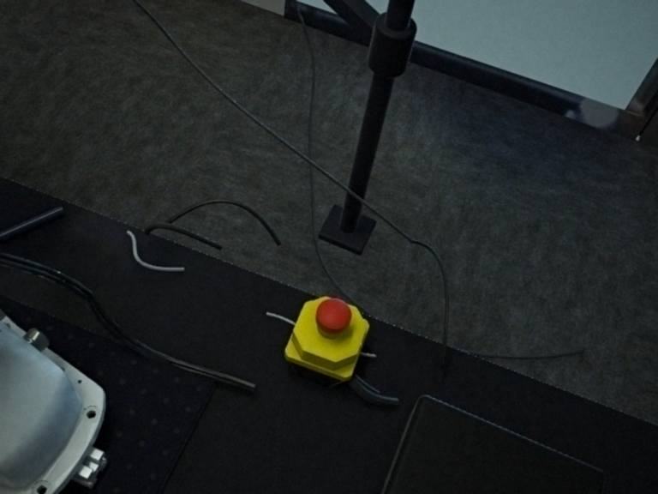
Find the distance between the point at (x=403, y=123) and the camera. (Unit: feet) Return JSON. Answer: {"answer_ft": 7.5}
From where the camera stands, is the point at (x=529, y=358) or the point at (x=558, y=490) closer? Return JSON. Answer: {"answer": "point at (x=558, y=490)"}
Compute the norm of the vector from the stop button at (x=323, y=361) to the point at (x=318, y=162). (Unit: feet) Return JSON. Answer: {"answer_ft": 4.6}
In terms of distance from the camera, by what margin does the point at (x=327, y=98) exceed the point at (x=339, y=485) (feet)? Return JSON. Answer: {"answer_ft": 5.0}
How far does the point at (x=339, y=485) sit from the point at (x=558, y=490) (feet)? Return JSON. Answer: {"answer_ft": 0.7}
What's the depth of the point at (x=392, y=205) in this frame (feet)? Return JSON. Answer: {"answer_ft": 6.8}
